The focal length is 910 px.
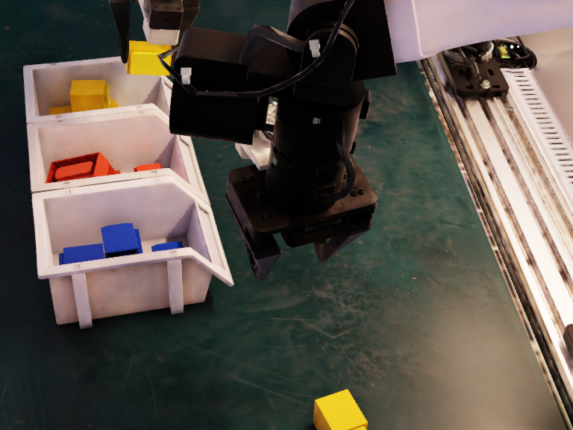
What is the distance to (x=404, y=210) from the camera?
103.4 cm

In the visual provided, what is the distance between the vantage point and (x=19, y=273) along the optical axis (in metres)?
0.936

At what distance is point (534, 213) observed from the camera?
1054 millimetres

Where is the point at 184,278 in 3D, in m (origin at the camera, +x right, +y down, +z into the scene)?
(-0.099, 0.061, 0.885)

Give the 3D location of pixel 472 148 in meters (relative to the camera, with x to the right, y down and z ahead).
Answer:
(0.230, -0.083, 1.130)

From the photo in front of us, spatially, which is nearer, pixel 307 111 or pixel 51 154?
pixel 307 111

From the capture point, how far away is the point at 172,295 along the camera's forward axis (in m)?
0.884

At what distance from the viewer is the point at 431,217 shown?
40.37 inches

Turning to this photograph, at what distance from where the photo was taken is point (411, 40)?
56.4cm

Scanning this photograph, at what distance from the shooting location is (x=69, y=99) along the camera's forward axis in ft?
3.669

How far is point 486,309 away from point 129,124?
1.430ft

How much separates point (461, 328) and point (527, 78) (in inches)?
19.31

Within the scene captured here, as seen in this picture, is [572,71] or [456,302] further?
[572,71]

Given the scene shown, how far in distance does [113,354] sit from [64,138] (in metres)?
0.276

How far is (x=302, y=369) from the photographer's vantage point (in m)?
0.854

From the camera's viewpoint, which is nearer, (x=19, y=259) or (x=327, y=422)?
(x=327, y=422)

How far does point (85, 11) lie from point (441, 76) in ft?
1.739
